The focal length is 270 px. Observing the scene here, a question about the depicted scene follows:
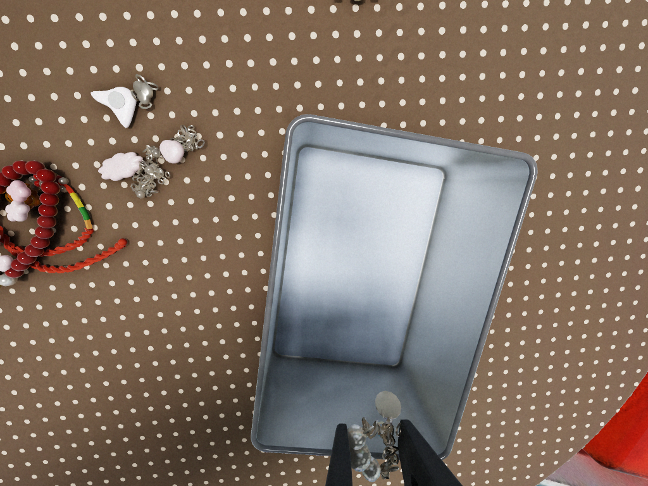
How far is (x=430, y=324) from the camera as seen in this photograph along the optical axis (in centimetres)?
16.5

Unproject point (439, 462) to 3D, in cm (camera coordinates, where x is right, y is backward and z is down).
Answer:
(3.3, -7.6, 6.2)

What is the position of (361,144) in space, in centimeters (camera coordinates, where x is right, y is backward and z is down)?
(1.8, -13.4, -4.9)

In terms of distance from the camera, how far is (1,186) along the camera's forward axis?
14.8cm

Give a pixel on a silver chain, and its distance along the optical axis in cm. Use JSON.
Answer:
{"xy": [359, 461], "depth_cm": 9.4}

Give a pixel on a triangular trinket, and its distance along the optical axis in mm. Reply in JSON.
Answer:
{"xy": [110, 98], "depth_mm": 144}

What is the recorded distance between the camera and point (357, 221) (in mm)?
173

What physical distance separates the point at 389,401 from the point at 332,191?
116 millimetres

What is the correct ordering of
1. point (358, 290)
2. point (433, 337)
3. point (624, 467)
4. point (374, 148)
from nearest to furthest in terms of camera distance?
point (374, 148)
point (433, 337)
point (358, 290)
point (624, 467)

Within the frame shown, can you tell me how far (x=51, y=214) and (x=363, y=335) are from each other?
20.4 centimetres

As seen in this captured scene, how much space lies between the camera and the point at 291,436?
133 millimetres

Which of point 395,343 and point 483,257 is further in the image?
point 395,343

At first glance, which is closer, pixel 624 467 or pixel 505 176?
pixel 505 176

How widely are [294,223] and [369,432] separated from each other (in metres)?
0.116

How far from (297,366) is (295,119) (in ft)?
0.516

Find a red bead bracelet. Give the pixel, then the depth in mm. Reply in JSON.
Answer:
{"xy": [25, 168], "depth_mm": 144}

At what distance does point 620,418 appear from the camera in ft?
2.416

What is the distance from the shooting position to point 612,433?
0.742 m

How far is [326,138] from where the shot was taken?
0.132 meters

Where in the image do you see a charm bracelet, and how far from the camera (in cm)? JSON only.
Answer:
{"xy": [171, 149], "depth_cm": 14.9}

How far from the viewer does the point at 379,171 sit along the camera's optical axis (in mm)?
167
